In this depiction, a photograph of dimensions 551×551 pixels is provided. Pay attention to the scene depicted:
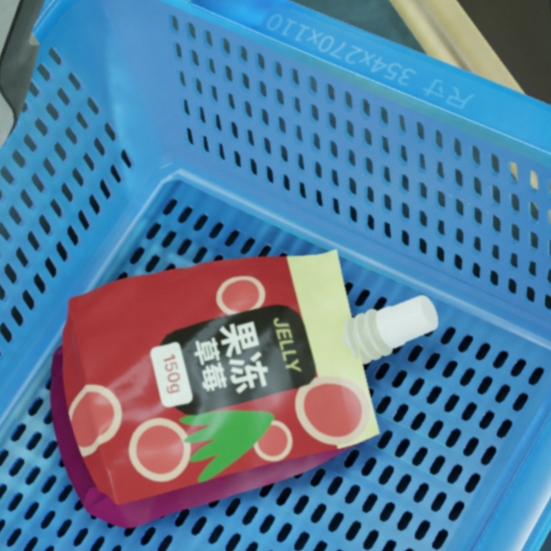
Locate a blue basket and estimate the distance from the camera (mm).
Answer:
(509, 506), 722 mm

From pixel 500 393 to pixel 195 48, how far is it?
0.17 metres

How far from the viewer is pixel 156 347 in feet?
2.77

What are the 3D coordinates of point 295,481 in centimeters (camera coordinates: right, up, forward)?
(0.7, -7.5, 84.5)

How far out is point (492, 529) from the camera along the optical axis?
0.72 meters

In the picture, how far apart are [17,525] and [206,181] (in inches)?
6.14

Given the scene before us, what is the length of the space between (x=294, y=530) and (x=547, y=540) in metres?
0.09

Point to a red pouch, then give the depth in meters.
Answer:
(180, 391), 0.836 meters

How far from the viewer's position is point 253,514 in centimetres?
84.8

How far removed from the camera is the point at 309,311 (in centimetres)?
85.2

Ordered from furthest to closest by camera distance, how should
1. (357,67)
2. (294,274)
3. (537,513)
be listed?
(294,274) → (357,67) → (537,513)

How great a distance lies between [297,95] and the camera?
834 millimetres

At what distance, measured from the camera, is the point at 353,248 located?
883mm

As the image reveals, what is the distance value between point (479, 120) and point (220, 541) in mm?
183

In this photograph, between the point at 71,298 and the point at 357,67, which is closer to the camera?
the point at 357,67

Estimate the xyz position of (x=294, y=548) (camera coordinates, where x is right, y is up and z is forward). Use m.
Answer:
(0.007, -0.099, 0.839)

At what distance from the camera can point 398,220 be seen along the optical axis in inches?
33.71

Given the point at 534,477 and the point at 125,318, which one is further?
the point at 125,318

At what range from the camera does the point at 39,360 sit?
0.89 metres
